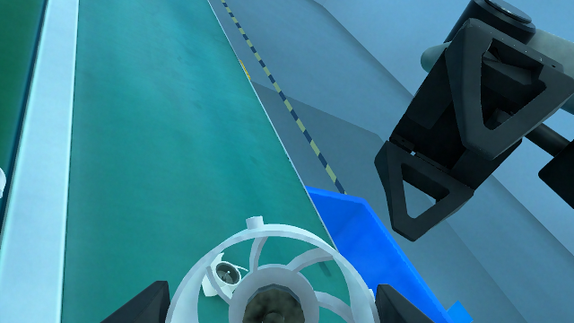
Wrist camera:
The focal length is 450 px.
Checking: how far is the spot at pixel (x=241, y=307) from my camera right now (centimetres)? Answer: 12.7 cm
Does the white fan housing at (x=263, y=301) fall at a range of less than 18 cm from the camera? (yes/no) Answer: yes
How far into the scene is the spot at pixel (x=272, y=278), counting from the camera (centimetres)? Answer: 12.8 cm
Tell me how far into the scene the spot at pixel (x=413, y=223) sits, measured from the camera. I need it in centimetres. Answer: 25.7 cm
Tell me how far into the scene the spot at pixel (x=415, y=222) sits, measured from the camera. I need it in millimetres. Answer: 258 mm
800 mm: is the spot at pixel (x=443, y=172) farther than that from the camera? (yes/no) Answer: no
